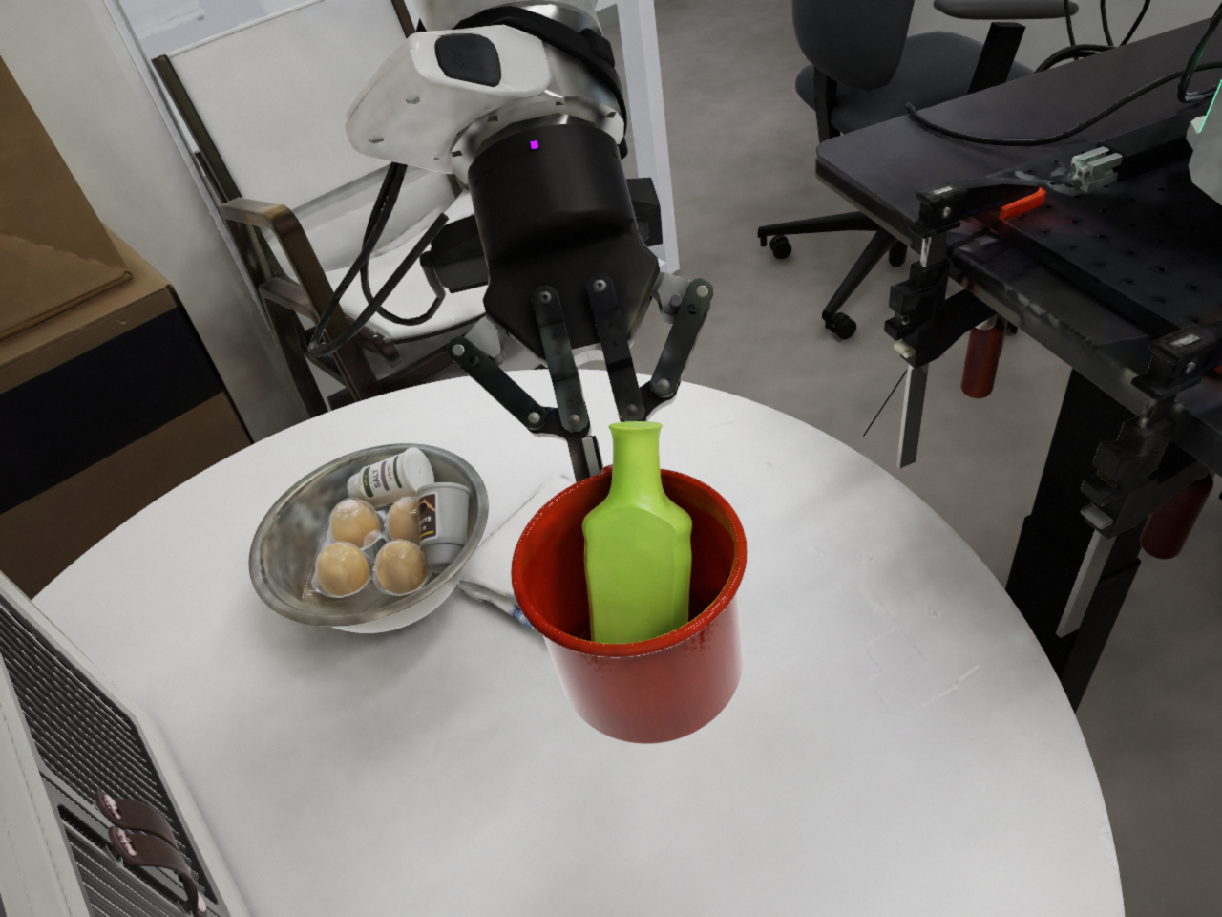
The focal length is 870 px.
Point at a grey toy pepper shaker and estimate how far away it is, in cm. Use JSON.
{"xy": [435, 532], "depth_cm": 70.6}
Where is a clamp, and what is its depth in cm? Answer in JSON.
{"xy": [1125, 477], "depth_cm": 51.6}
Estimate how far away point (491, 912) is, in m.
0.563
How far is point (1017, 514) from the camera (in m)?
1.668
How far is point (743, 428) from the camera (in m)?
0.855
